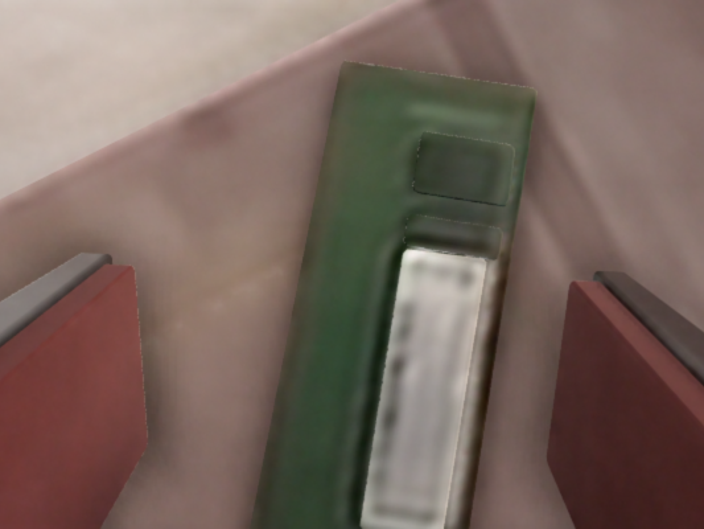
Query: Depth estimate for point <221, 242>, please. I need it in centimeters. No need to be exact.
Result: I'd estimate 10 cm.
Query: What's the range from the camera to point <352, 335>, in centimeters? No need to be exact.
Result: Its depth is about 9 cm.
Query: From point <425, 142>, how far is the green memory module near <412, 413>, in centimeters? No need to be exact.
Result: Somewhere around 4 cm.
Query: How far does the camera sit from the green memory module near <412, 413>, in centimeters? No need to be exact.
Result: About 9 cm from the camera.
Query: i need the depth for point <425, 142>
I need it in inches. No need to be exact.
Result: Maybe 4 in.
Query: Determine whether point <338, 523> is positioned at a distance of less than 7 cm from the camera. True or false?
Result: False.
